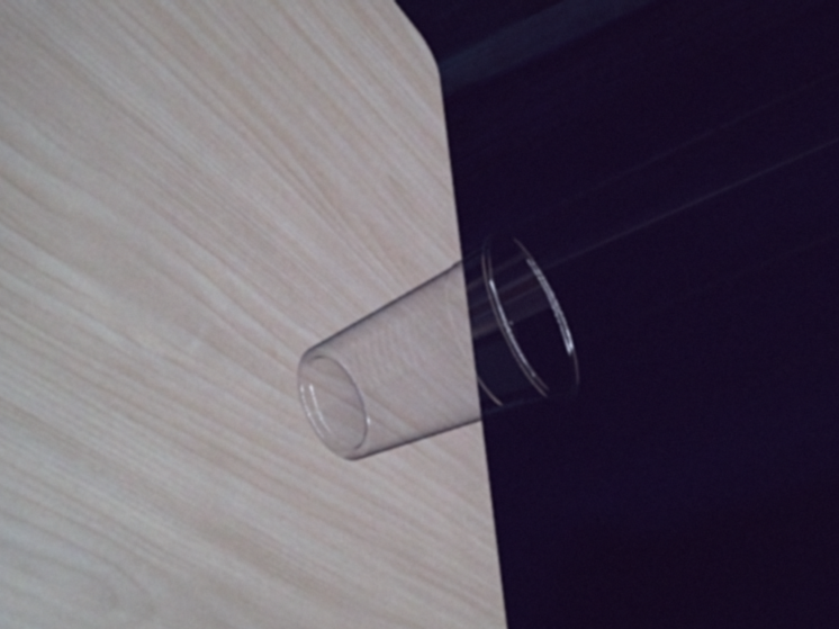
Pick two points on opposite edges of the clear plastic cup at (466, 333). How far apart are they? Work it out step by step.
True size ≈ 10.8 cm
Edges: (296, 379), (561, 309)
Apparent size = √((561 − 296)² + (379 − 309)²) = 274 px
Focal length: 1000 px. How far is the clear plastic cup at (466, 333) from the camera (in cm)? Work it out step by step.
Depth = focal length × true size / apparent size = 1000 × 10.8 / 274 = 39.4 cm
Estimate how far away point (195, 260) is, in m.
0.36
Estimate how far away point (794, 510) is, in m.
1.37
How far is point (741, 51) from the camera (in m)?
1.89
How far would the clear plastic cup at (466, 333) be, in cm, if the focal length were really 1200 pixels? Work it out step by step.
Depth = focal length × true size / apparent size = 1200 × 10.8 / 274 = 47.3 cm
